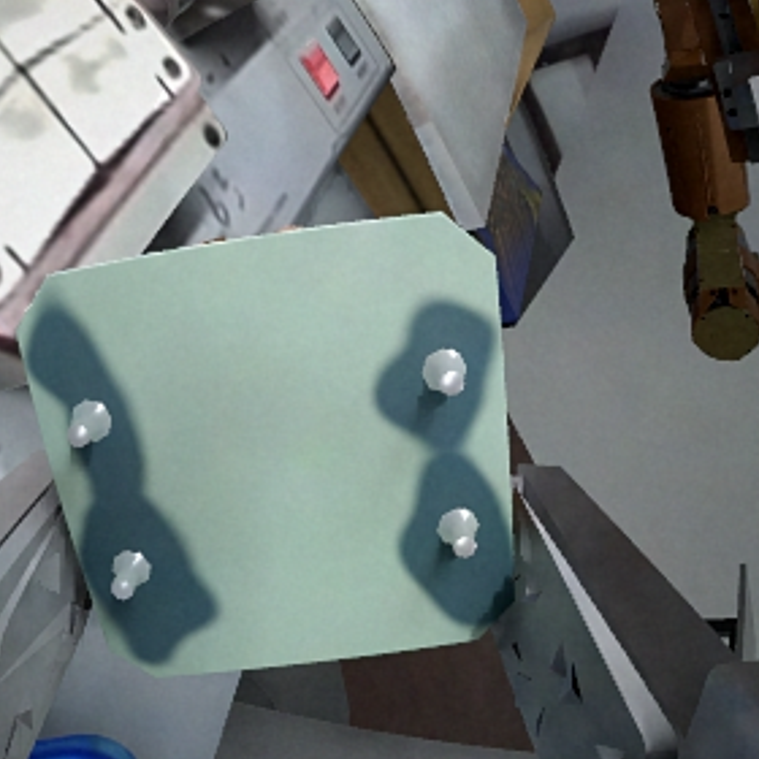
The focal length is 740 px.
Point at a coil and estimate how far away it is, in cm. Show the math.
Pixel: (296, 388)
Edge pixels: (54, 475), (506, 418)
Span in pixels = √((506 − 54)² + (475 − 418)²) = 456 px
Actual span ≈ 3.6 cm
Distance from the camera = focal length × actual span ÷ span in pixels = 740 × 3.6 ÷ 456 = 5.8 cm
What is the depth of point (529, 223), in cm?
132.4
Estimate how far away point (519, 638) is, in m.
0.06
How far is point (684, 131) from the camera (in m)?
0.42
